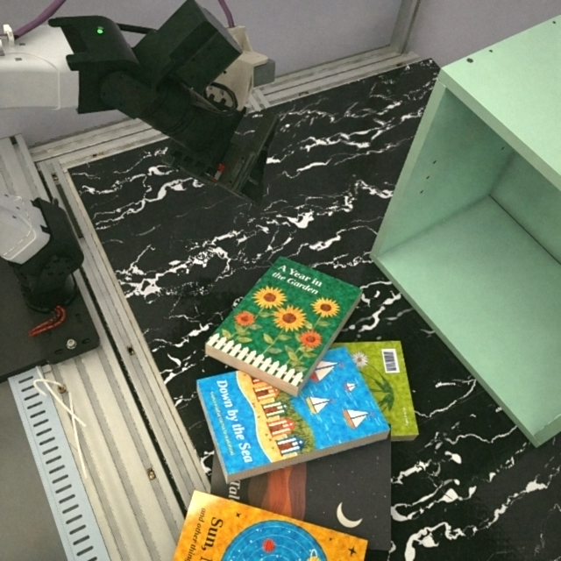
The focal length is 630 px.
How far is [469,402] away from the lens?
844 millimetres

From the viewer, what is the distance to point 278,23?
1.085m

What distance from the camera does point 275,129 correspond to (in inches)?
28.24

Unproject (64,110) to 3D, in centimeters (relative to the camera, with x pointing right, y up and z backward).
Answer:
(-34.8, 27.3, -102.1)

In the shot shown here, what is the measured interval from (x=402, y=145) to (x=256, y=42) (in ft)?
1.016

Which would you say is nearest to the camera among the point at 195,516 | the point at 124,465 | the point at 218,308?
the point at 195,516

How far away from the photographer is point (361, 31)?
3.931ft

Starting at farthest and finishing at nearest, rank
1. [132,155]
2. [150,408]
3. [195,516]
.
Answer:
[132,155] → [150,408] → [195,516]

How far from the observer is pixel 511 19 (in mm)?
1013

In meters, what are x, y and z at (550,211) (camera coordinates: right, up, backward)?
(0.396, 0.101, -0.929)

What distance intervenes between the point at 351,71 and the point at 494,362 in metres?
0.641

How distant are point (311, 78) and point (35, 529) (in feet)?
2.893

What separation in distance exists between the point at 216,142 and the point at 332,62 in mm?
598

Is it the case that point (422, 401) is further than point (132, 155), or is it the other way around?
point (132, 155)

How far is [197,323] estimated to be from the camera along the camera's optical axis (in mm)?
868

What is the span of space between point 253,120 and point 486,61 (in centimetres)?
49.2

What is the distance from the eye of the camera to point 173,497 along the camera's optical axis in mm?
745

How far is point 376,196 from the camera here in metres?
1.016

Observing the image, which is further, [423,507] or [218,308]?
[218,308]

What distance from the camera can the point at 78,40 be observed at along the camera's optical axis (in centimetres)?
56.4

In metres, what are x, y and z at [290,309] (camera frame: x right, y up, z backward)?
(0.013, -0.039, -0.835)

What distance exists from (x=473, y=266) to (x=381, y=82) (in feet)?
1.364

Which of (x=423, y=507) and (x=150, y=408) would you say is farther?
(x=150, y=408)
